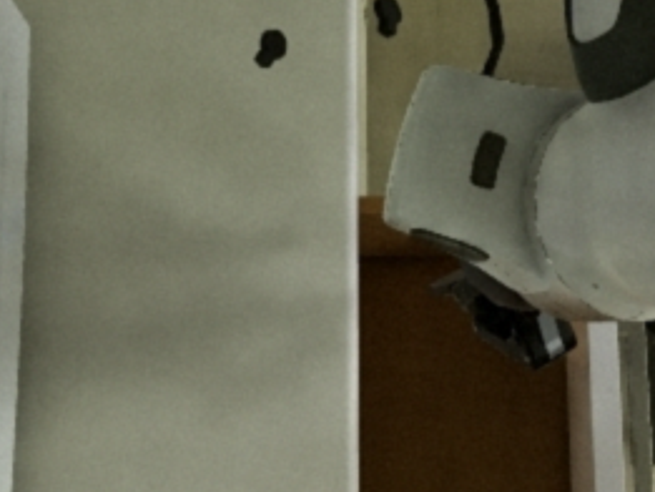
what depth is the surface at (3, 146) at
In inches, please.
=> 27 in.
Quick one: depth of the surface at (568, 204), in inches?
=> Approximately 17 in.
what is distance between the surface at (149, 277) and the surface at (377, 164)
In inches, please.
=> Looks like 37 in.
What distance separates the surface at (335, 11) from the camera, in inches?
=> Its depth is about 31 in.
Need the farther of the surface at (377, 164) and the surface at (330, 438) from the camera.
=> Looks like the surface at (377, 164).
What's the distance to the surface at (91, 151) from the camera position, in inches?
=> Close to 30 in.
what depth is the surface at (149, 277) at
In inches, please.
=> Maybe 29 in.
